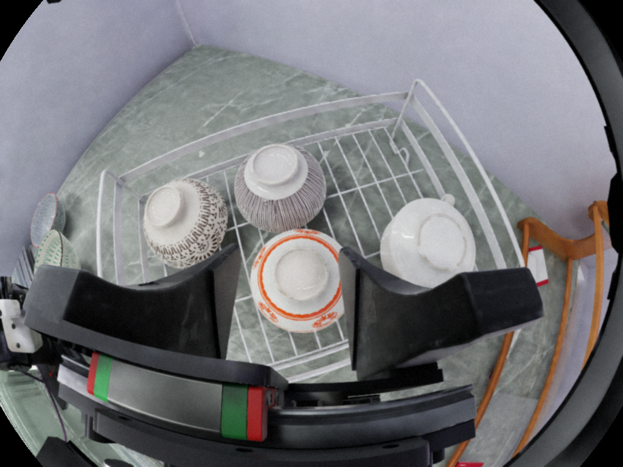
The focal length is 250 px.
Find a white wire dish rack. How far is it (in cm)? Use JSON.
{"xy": [333, 106], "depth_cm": 26.6}
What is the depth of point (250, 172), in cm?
24.8
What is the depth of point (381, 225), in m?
0.34
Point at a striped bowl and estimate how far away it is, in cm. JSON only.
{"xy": [280, 197], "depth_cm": 24.4}
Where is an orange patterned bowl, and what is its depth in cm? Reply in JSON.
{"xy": [302, 274], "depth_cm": 20.9}
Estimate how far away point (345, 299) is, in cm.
13.1
